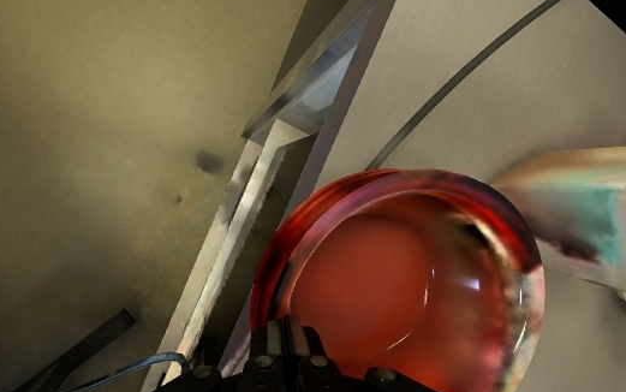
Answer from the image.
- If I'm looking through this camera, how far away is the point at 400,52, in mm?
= 229
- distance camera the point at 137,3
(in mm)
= 902
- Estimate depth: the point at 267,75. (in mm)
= 1100
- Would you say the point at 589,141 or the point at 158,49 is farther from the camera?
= point at 158,49
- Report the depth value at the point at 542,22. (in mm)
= 278
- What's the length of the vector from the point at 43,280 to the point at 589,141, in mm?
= 1360
